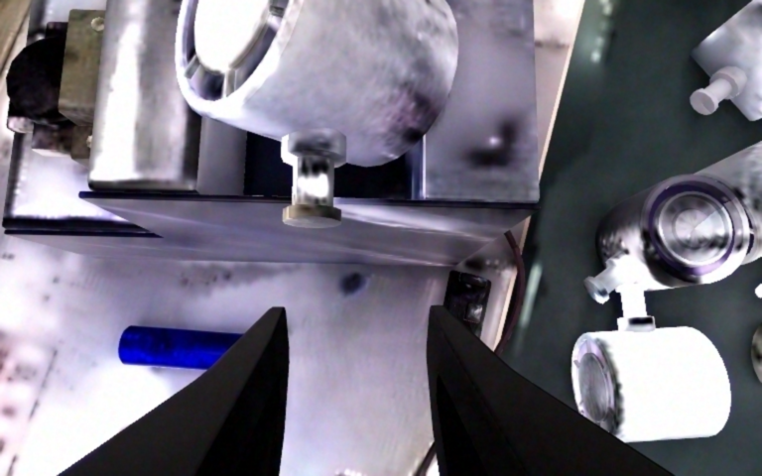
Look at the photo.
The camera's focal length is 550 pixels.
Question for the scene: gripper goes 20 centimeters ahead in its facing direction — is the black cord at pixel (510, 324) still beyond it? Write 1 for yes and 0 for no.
0
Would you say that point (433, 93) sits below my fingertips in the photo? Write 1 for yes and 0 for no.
0
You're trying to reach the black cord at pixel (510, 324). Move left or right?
right
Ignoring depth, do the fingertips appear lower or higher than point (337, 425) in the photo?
higher
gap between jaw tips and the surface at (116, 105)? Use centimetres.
9.2
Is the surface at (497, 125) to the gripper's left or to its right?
right
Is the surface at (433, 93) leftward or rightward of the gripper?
right
